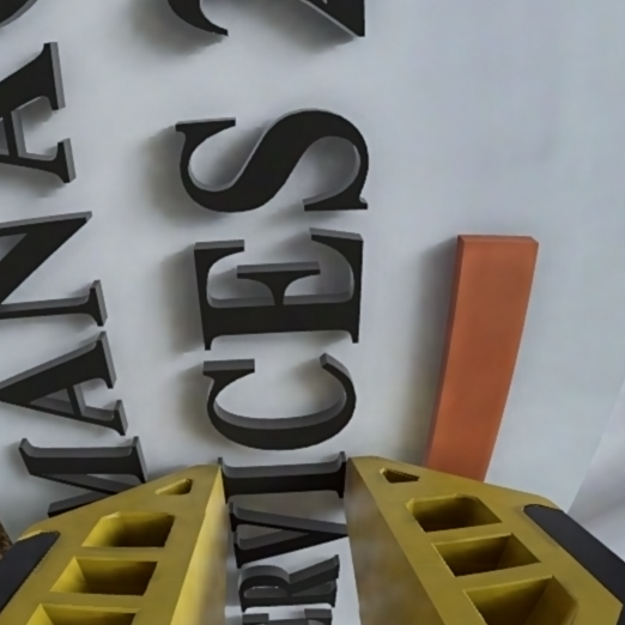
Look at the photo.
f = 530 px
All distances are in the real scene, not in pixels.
- How far would I have to move to get from the spot at pixel (x=22, y=538) to the spot at pixel (x=489, y=444) in a straight line?
- roughly 0.079m
- For this image, determine the depth of the spot at pixel (x=489, y=444).
- The depth is 0.092m.
- Is the spot at pixel (x=103, y=396) less than 0.037m from the camera? True or false?
- False
